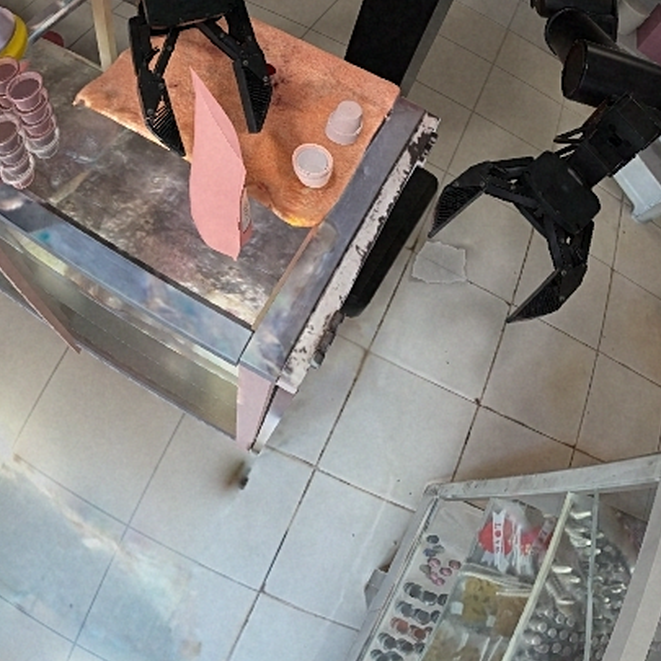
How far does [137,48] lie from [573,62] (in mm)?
467

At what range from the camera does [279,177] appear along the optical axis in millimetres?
625

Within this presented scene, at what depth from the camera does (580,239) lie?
1.525 ft

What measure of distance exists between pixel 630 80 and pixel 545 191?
193 mm

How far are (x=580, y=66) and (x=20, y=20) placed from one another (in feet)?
2.61

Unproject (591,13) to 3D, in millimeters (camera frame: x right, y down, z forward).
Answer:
(366, -450, 590)

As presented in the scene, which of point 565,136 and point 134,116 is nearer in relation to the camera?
point 565,136

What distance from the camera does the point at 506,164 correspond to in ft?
1.55

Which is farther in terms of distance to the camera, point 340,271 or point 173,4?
point 340,271

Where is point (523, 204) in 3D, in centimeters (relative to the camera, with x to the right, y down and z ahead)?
(18.9, -12.3, 48.4)

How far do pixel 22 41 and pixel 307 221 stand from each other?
521 mm

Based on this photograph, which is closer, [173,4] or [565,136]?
[173,4]

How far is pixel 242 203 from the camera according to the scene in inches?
19.58

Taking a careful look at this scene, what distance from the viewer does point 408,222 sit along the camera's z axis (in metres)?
1.57

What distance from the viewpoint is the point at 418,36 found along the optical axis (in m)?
0.94

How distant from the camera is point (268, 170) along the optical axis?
625 mm

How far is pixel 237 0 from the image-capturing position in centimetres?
41.1
